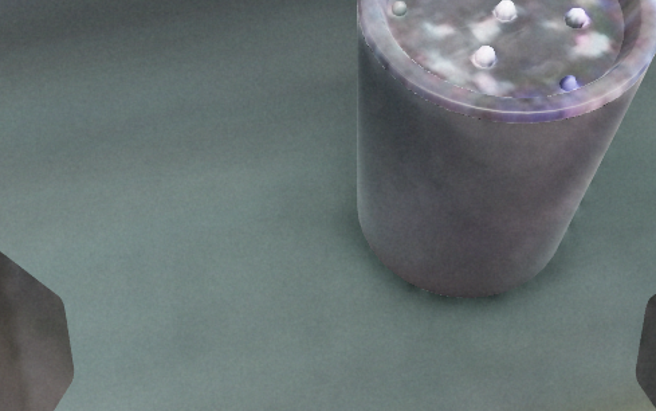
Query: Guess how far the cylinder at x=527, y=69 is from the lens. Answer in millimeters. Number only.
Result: 172
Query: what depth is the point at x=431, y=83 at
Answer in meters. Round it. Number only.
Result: 0.16
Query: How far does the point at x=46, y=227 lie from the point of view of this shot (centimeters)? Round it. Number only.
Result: 26
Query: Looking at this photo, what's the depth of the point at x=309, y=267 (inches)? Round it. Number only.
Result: 10
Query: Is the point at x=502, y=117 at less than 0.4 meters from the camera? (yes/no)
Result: yes
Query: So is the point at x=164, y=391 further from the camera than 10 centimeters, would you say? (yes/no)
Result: yes
